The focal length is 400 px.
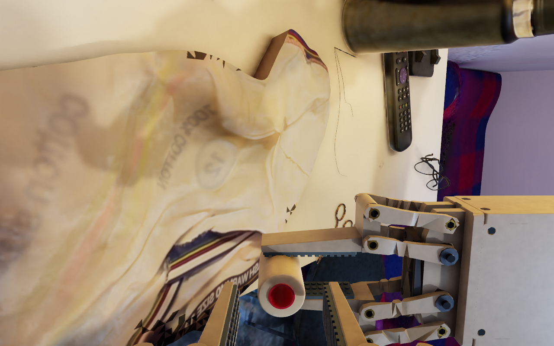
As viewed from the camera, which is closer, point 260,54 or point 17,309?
point 17,309

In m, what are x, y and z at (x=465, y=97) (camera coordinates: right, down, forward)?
(0.905, -0.360, 1.920)

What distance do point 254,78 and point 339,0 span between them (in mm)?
217

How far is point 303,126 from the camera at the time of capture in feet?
1.60

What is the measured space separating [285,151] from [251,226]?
97mm

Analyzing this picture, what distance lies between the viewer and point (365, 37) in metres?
0.52

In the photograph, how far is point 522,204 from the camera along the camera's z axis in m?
0.23

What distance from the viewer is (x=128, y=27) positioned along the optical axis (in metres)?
0.33

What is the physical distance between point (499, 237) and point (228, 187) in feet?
0.84

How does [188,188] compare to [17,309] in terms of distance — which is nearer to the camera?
[17,309]

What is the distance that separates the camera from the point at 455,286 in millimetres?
234

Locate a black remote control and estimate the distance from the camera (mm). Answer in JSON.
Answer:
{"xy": [395, 68], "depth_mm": 618}

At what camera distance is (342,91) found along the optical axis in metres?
0.56

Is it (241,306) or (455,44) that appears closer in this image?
(455,44)

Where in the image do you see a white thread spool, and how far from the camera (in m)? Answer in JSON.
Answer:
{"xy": [288, 280], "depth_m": 0.208}

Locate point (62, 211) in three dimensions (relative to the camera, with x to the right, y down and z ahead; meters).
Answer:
(-0.145, 0.026, 0.270)

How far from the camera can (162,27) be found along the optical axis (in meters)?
0.35

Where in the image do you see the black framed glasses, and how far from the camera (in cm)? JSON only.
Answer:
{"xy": [430, 164], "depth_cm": 74.9}

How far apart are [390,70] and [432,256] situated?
1.490 feet

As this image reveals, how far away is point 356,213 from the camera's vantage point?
0.24 metres
